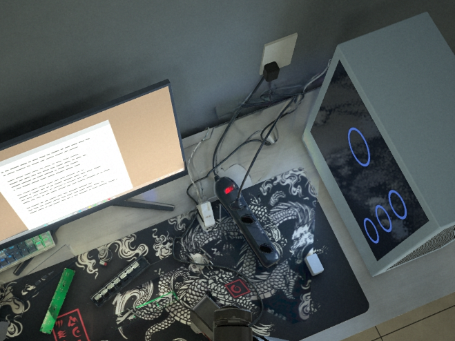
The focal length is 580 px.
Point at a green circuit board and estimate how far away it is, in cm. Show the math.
Pixel: (50, 322)
Edge pixels: (44, 333), (70, 269)
Size in the image = √((70 - 44)² + (333 - 269)²) = 69 px
Real size ≈ 16.1 cm
Distance = focal length × real size / size in the image = 580 × 16.1 / 69 = 135.3 cm
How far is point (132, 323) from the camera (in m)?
1.38
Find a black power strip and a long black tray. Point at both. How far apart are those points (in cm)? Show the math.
Black power strip: pixel (241, 212), depth ≈ 141.5 cm
Long black tray: pixel (119, 277), depth ≈ 141.2 cm
Difference in the image plane ≈ 33.7 cm
Depth difference = 141.5 - 141.2 = 0.3 cm
Total distance = √(difference in the image plane² + depth difference²) = √(33.7² + 0.3²) = 33.7 cm
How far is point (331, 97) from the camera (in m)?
1.22
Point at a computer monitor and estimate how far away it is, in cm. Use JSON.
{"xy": [117, 152], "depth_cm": 122.5}
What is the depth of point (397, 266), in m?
1.41
